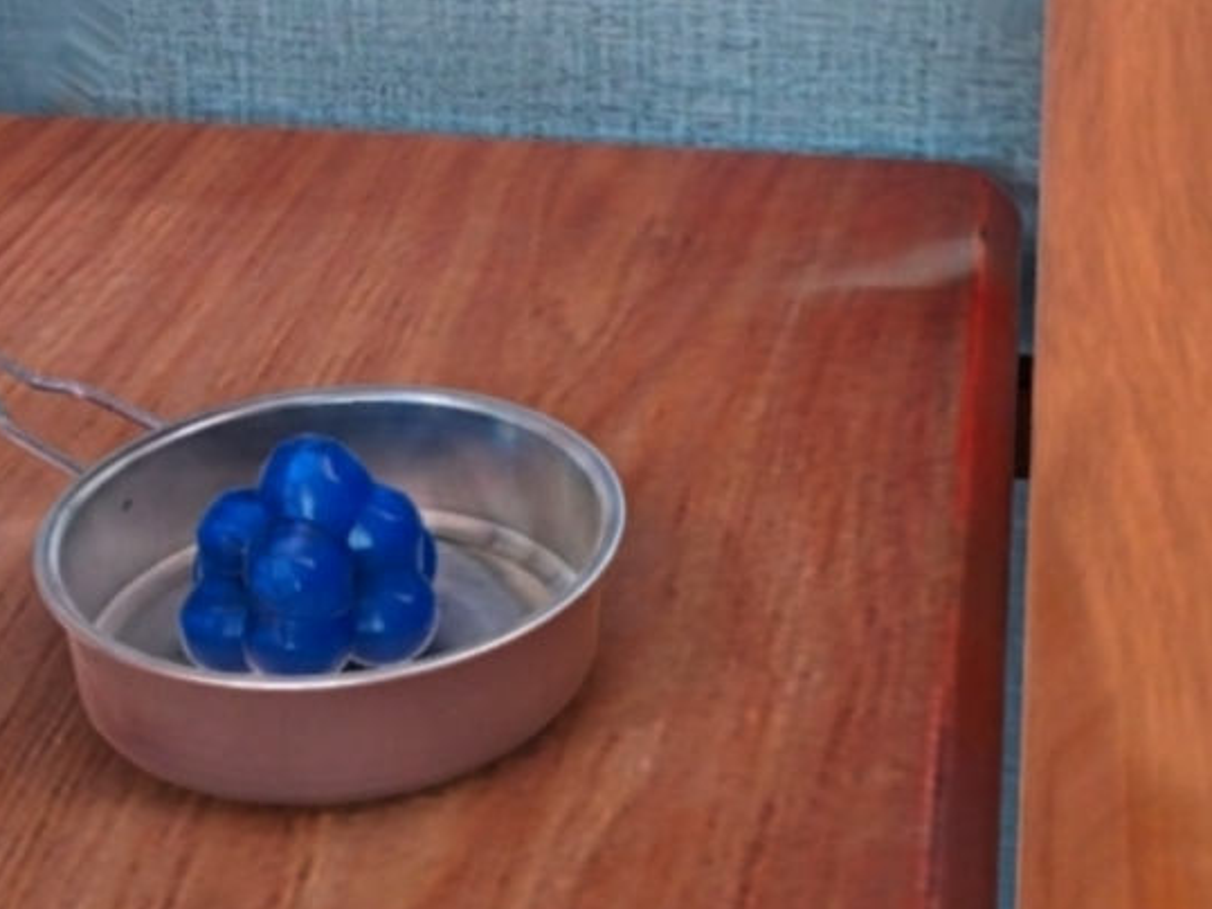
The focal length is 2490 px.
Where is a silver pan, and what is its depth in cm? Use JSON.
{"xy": [365, 736], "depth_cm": 39.4}
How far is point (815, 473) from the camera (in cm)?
50.5
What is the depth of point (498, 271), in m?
0.590
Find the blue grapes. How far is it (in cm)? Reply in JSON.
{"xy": [311, 536], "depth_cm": 42.2}
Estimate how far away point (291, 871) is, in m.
0.389
